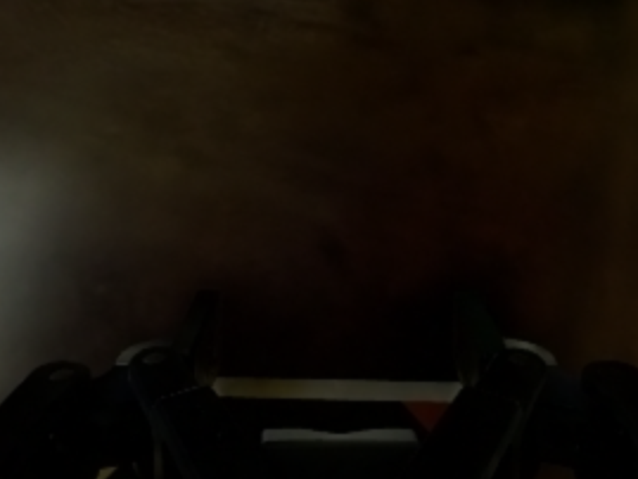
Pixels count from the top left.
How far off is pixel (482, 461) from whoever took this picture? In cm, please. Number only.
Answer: 11.5
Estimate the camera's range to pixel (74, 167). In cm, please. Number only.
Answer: 22.0
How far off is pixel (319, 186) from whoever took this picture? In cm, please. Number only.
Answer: 21.4
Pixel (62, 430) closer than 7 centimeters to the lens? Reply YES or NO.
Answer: NO
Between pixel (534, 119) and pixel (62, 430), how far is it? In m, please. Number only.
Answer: 0.162
